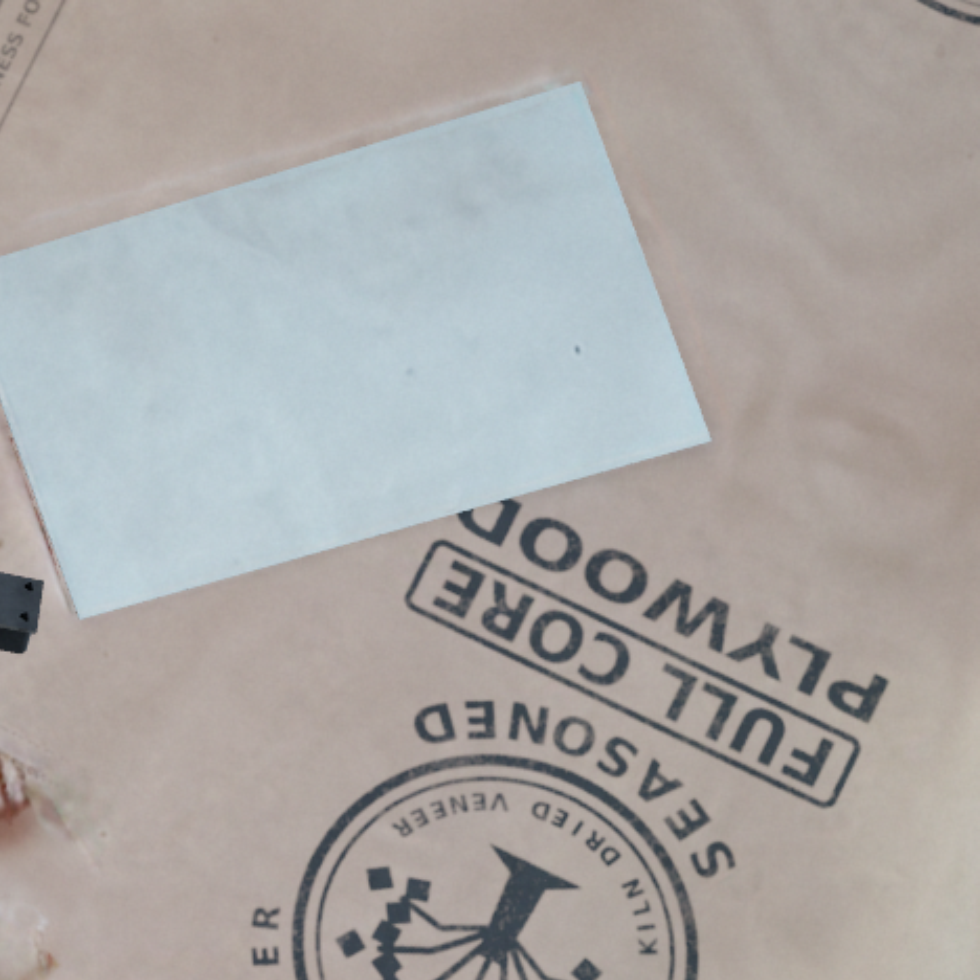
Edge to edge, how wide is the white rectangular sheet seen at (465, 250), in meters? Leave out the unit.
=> 0.20
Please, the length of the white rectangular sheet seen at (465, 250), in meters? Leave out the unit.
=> 0.33
